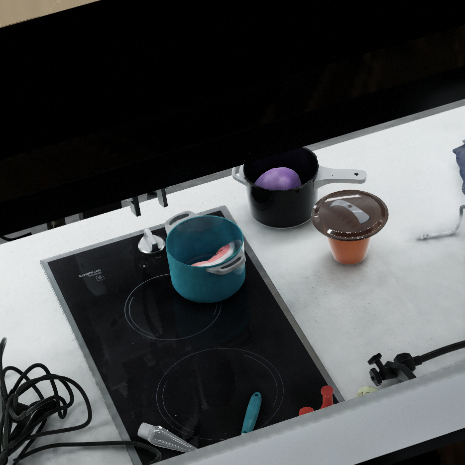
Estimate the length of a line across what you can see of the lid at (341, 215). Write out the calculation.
Actual size ≈ 11.2 cm
Edge pixels: (311, 215), (388, 215)
Size in pixels = 388 − 311 = 77 px
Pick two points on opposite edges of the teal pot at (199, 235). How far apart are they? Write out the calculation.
Actual size ≈ 13.4 cm
Edge pixels: (201, 215), (210, 302)
Size in pixels = √((210 − 201)² + (302 − 215)²) = 87 px
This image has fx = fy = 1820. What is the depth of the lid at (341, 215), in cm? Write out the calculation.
Depth = focal length × actual size ÷ size in pixels = 1820 × 11.2 ÷ 77 = 264.7 cm
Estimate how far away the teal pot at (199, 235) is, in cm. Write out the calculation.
Depth = focal length × actual size ÷ size in pixels = 1820 × 13.4 ÷ 87 = 280.3 cm
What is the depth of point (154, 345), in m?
2.582
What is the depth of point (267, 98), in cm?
202.0
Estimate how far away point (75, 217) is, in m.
4.210
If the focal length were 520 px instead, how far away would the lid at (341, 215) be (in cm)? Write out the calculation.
Depth = focal length × actual size ÷ size in pixels = 520 × 11.2 ÷ 77 = 75.6 cm
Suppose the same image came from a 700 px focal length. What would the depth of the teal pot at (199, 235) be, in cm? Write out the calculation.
Depth = focal length × actual size ÷ size in pixels = 700 × 13.4 ÷ 87 = 107.8 cm
